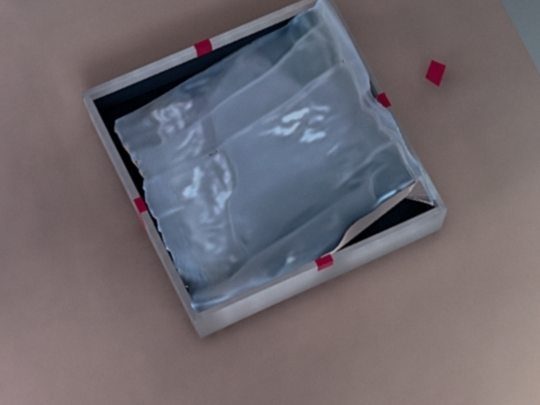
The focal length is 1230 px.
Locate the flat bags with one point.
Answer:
[335,133]

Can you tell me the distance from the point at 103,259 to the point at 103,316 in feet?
0.125

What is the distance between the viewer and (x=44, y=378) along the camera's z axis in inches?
30.43

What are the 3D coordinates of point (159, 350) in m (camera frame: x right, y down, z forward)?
(-0.069, 0.093, 0.782)

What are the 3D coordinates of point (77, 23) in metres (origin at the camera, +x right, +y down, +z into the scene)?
(-0.134, -0.125, 0.868)

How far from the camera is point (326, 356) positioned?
78.4 centimetres

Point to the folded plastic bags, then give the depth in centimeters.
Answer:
[153, 146], 81.0 centimeters

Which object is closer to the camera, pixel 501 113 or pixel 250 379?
pixel 250 379

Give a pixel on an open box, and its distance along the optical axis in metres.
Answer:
(127, 94), 0.821 metres

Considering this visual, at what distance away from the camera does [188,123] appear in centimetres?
82.1

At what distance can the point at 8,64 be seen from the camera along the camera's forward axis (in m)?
0.854

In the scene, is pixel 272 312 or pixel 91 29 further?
pixel 91 29

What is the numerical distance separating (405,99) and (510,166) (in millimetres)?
87

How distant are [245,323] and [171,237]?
7.5 centimetres

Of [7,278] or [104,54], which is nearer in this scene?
[7,278]

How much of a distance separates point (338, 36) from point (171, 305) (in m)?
0.207

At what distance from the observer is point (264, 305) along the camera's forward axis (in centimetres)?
78.6

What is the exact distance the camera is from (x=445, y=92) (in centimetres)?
85.8

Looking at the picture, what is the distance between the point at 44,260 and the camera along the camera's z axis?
2.630 ft

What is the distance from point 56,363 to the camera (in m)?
0.777
